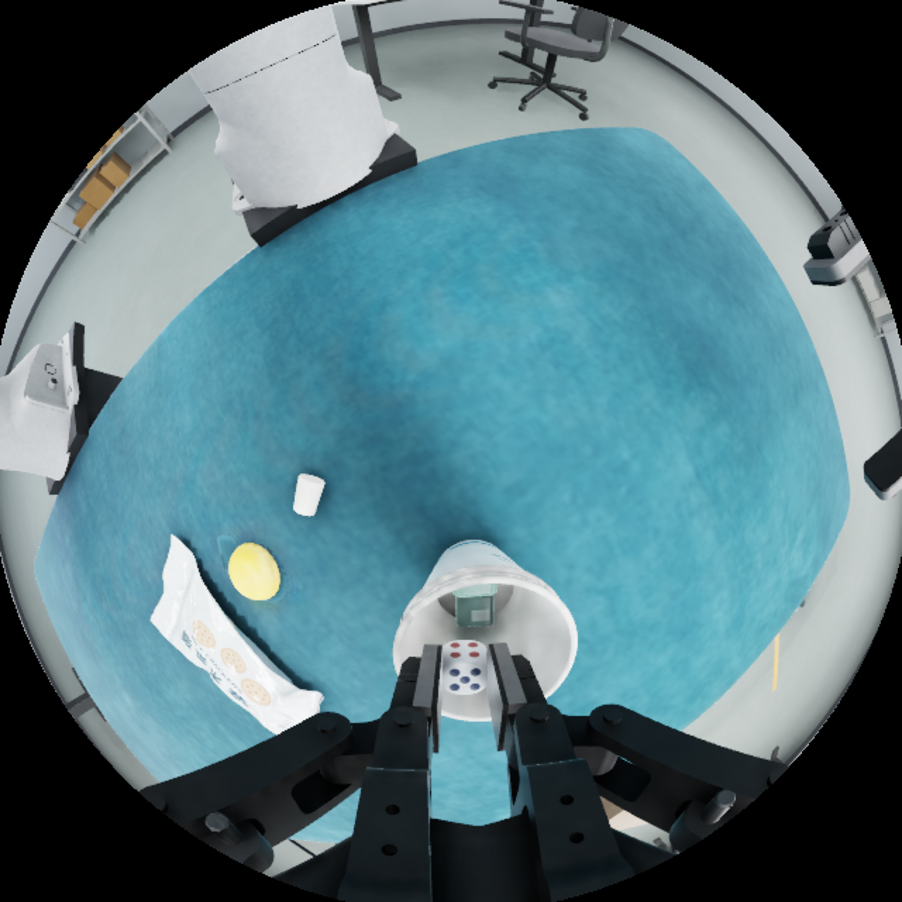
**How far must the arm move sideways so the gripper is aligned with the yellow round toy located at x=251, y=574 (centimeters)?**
Left 14.9 centimeters

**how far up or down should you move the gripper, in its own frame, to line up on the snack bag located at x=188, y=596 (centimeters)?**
Down 4.5 centimeters

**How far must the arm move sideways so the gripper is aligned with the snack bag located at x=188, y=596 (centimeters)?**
Left 23.6 centimeters

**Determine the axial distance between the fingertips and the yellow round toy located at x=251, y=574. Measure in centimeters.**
9.4 centimeters

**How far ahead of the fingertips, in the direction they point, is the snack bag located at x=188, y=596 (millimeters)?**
100 millimeters

